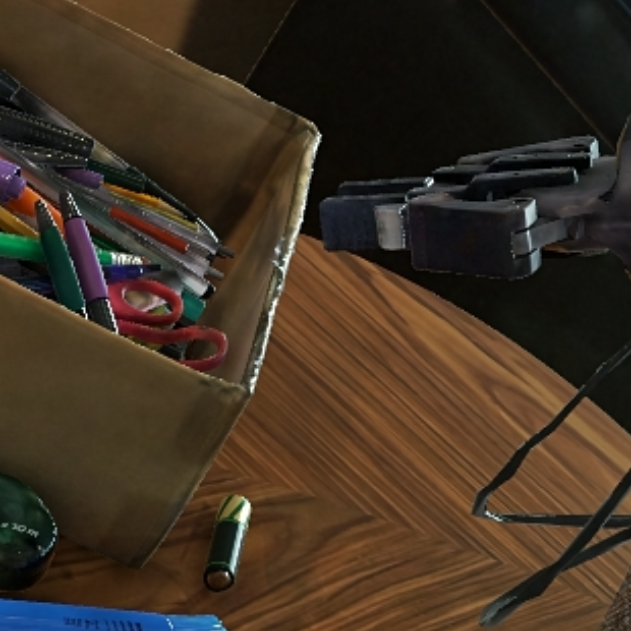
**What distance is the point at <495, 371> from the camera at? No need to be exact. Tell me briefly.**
Looks like 219 centimetres.

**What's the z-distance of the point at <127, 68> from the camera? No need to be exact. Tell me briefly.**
207 centimetres or so.

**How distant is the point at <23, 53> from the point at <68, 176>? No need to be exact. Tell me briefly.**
Just about 6 centimetres.

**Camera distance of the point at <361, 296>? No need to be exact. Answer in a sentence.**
Its depth is about 219 centimetres.

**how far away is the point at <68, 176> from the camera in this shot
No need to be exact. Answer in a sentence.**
The depth is 207 centimetres.

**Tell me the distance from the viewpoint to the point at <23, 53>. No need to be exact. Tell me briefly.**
About 208 centimetres from the camera.

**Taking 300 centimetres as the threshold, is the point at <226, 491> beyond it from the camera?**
nope

